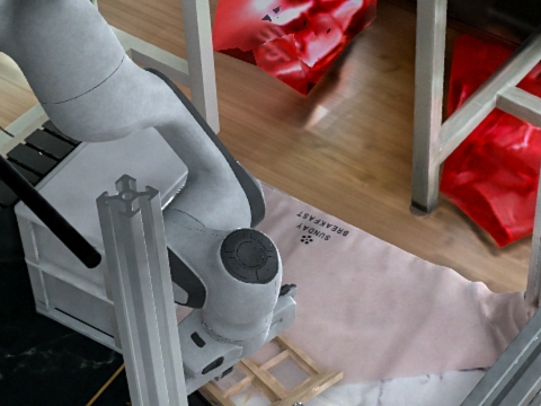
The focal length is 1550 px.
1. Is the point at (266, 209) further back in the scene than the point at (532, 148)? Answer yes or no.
No
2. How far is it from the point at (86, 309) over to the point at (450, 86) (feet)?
About 5.5 feet
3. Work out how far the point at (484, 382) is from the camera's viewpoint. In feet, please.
About 3.0 feet
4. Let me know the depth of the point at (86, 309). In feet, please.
About 6.8 feet
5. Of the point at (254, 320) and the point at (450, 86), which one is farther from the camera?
The point at (450, 86)
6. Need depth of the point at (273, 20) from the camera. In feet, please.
About 12.0 feet
